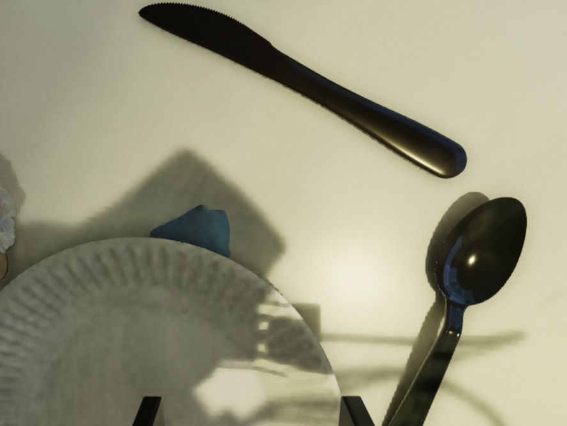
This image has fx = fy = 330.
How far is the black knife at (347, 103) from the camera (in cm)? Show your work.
True span ≈ 18.2 cm
Edges: (158, 2), (465, 167)
Span in the image = √((465 - 158)² + (167 - 2)²) = 349 px
Depth = focal length · true span / span in the image = 330 · 18.2 / 349 = 17.2 cm
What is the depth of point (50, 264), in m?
0.174
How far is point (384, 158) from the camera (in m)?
0.176
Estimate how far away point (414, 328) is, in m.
0.184
